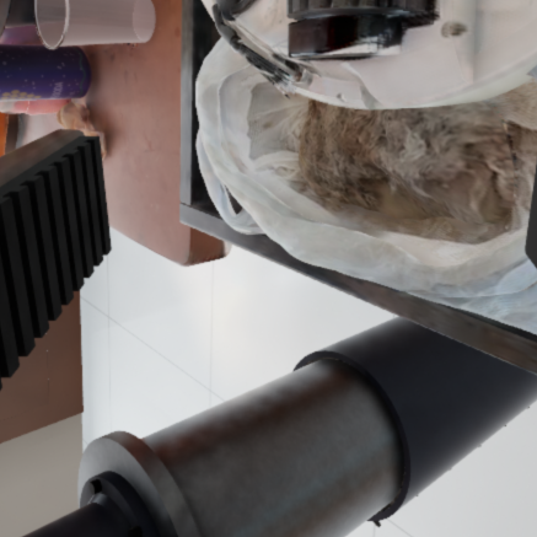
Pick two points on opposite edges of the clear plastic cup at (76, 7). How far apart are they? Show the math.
Real span ≈ 11.9 cm
Edge pixels: (33, 7), (154, 7)
Span in pixels = 154 − 33 = 121 px
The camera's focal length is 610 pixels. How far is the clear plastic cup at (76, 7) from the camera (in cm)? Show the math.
Depth = focal length × real span ÷ span in pixels = 610 × 11.9 ÷ 121 = 60.0 cm
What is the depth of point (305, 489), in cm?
49.7
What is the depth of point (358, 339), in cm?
66.3
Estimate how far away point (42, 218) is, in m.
0.079
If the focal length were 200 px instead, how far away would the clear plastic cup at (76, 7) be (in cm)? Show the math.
Depth = focal length × real span ÷ span in pixels = 200 × 11.9 ÷ 121 = 19.7 cm
